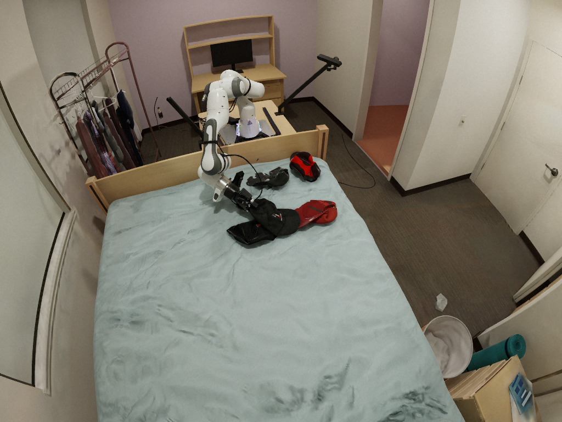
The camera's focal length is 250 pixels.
Range to the black cap @ column 280, row 224?
1.19 m
Is the surface at column 292, row 144 less than 0.8 m from the camera? True or false?
false
How far away does the dark cap @ column 247, row 233 sit from the point where this was shot?
1.15 m
What's the depth of the red cap @ column 314, row 208 in this frame?
1.29 m
Please report the distance between the lens and the surface at column 338, row 287.
0.99 m
